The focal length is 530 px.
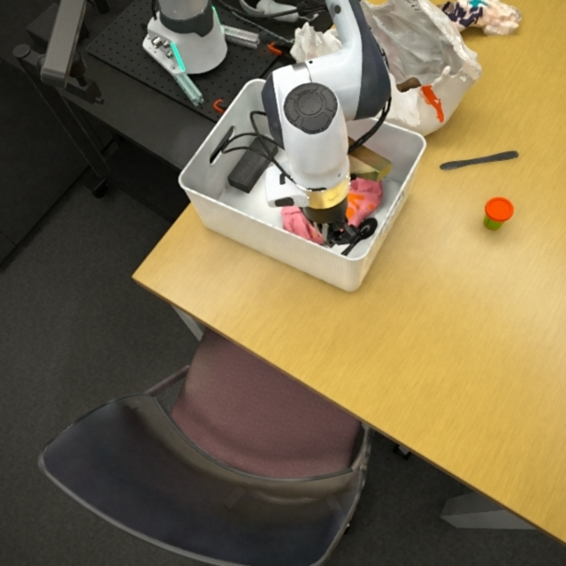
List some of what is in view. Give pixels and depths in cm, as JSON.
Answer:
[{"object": "black knife", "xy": [469, 162], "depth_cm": 111.2}, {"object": "green container", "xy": [499, 214], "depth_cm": 99.9}]

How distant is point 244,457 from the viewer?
1.150 meters

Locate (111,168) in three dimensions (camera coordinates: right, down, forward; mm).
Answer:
(-715, -479, 2207)

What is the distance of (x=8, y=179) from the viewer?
2.111m

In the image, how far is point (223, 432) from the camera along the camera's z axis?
3.856ft

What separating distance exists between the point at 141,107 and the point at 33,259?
4.281 ft

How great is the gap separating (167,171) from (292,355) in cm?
142.9

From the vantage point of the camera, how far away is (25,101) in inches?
79.21

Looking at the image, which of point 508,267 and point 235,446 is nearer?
point 508,267

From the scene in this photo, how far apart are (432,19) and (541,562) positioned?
5.281 ft

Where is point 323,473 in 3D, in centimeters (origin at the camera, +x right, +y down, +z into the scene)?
(8.5, 40.4, 111.9)

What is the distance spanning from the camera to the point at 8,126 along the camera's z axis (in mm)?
2000

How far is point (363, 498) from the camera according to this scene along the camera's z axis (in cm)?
178.4

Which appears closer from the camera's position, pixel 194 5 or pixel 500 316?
pixel 500 316

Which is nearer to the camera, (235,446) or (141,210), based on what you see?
(235,446)

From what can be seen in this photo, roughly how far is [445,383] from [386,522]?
102.4 centimetres

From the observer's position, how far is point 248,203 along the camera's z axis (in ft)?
3.689

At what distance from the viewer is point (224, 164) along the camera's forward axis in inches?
43.31
